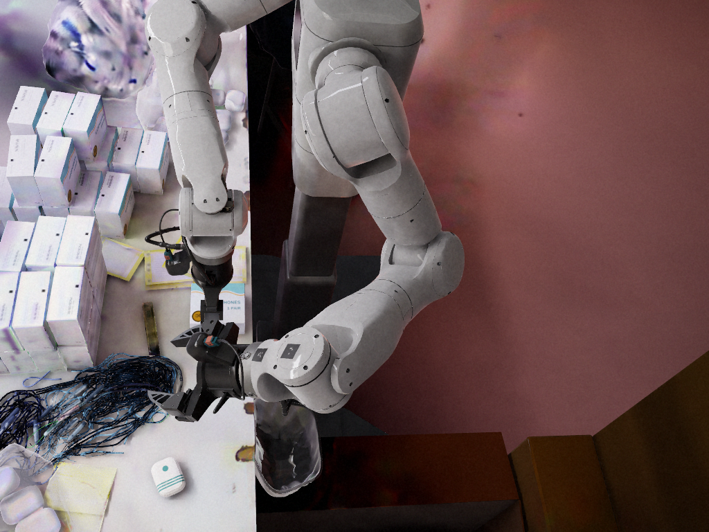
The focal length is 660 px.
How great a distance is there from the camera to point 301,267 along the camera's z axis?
4.799 feet

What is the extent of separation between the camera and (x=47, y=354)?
1.13m

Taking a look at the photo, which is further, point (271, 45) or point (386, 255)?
point (271, 45)

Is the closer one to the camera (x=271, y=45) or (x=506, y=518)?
(x=506, y=518)

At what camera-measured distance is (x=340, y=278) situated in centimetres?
219.5

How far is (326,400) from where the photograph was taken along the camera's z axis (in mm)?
828

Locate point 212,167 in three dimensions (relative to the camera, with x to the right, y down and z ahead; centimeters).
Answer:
(-22.0, -15.1, 102.4)

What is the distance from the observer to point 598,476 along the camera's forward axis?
1.47 m

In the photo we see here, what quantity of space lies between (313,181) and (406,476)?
71.7 centimetres

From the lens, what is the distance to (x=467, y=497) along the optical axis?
1.48m

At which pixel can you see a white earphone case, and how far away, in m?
(166, 479), 1.098 m

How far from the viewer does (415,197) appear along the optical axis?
946 millimetres

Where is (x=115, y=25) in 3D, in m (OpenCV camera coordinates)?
(-0.562, -0.566, 1.563)

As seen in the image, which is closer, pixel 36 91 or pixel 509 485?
pixel 36 91

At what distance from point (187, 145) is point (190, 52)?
162 millimetres

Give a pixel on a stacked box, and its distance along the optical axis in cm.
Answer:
[77,298], 108.2 cm

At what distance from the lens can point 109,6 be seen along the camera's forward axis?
159.0 cm

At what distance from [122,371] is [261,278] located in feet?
3.15

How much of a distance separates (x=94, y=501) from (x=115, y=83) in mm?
925
